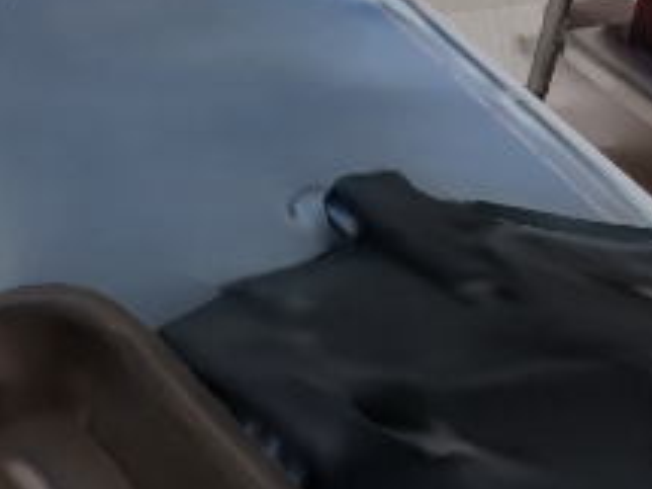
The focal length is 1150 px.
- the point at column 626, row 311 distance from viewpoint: 12 inches
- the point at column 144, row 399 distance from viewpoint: 10 inches
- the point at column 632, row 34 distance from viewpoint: 78 inches
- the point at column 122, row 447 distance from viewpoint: 10 inches
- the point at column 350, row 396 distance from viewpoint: 11 inches
